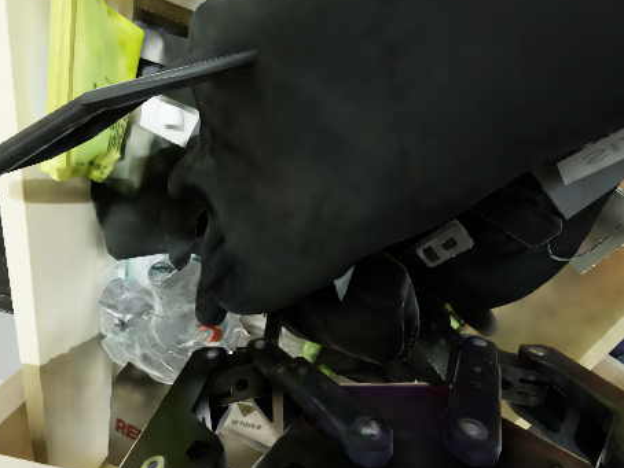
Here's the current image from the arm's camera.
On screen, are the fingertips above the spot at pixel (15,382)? yes
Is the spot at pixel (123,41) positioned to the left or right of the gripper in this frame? left
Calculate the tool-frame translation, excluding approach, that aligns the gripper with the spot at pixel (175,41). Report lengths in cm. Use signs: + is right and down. [-9.6, -15.2]
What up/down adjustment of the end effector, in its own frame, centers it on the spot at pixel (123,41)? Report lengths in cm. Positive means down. -14.8
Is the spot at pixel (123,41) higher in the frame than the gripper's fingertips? yes
